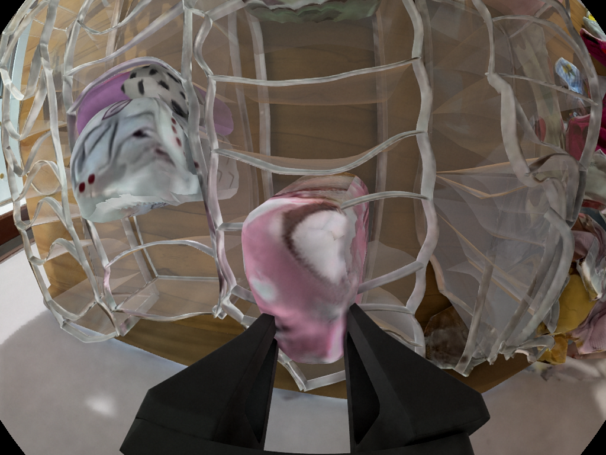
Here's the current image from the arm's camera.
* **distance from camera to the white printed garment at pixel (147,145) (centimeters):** 7.6
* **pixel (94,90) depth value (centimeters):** 8.1
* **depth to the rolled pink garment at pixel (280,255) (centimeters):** 7.9
